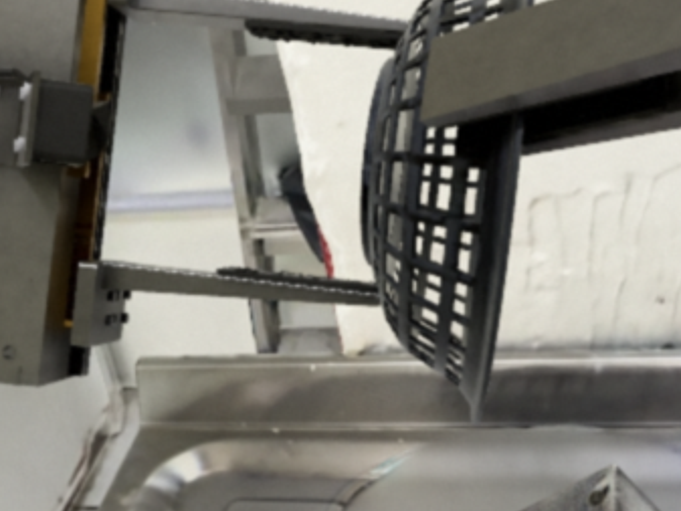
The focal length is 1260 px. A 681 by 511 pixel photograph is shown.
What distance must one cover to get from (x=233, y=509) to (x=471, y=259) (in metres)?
0.253

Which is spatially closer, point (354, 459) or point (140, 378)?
point (354, 459)

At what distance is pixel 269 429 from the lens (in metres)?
0.727

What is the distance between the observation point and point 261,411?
730mm

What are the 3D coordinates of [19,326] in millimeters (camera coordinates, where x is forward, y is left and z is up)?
(397, 101, -22)

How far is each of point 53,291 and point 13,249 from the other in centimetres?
1.9

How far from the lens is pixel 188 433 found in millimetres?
735

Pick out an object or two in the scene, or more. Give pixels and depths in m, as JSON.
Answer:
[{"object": "black oval basket", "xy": [382, 158], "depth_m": 0.319}]

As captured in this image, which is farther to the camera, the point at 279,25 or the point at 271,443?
the point at 271,443

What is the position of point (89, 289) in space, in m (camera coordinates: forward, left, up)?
(0.398, 0.079, -0.011)

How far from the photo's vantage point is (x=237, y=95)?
1.779 metres

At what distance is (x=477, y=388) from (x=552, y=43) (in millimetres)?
106

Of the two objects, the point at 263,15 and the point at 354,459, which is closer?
the point at 263,15

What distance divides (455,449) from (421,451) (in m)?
0.019

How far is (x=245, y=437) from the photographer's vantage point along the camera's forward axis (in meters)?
0.723

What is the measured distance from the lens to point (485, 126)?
0.986ft

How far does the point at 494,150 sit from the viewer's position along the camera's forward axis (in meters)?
0.293

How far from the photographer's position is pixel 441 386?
70.1 centimetres
